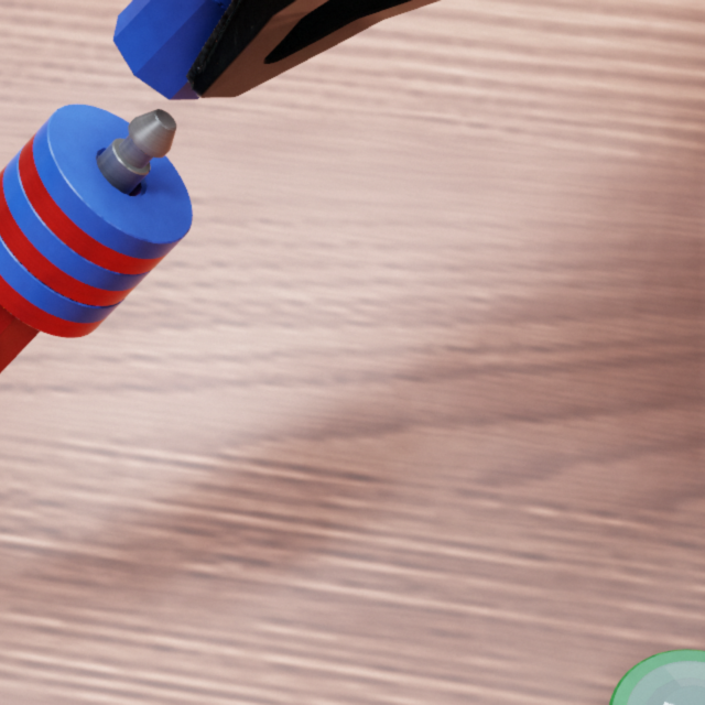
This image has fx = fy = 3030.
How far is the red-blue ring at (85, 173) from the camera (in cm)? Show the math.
Actual size: about 3.8 cm
Endpoints: (37, 130), (171, 250)
Apparent size = sqrt((171 - 37)^2 + (250 - 130)^2) = 180 px
Depth = focal length * actual size / apparent size = 3030 * 3.8 / 180 = 64.0 cm
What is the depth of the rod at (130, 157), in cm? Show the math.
Actual size: about 1.9 cm
Endpoints: (108, 181), (170, 114)
Apparent size = sqrt((170 - 108)^2 + (181 - 114)^2) = 91 px
Depth = focal length * actual size / apparent size = 3030 * 1.9 / 91 = 63.3 cm
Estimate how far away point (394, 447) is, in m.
0.806
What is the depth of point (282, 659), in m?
0.770
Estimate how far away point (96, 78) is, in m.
0.885
